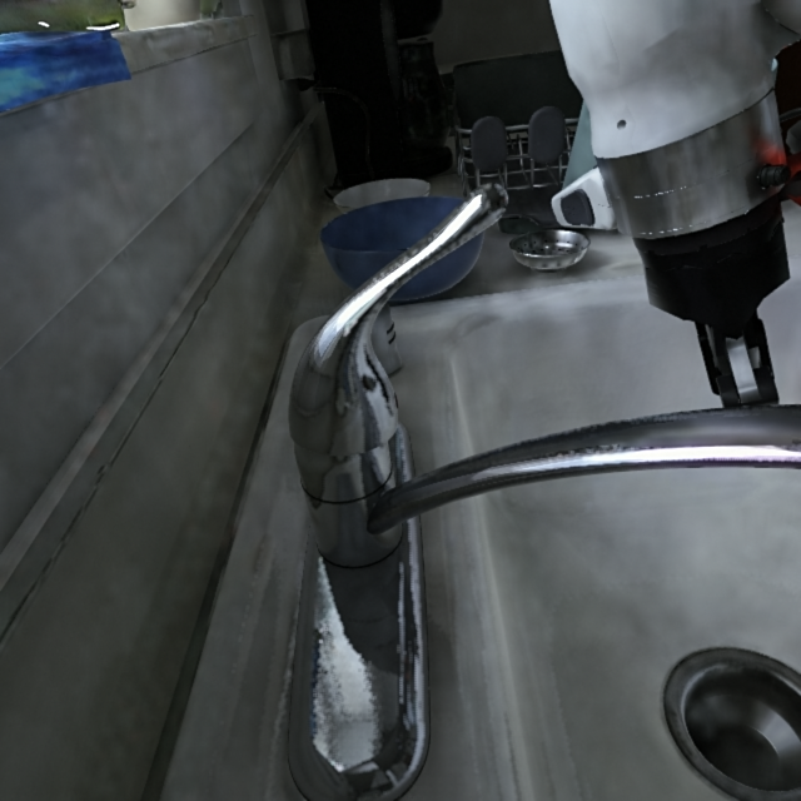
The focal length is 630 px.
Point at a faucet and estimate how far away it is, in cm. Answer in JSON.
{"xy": [371, 610], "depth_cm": 29.1}
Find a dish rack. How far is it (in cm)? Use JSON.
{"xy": [491, 134], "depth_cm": 67.4}
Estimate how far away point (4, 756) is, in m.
0.211
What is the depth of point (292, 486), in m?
0.392
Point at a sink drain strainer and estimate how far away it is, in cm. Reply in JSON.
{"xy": [572, 244], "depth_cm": 66.4}
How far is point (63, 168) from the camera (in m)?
0.286
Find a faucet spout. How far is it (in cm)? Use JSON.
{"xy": [528, 463], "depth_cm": 21.9}
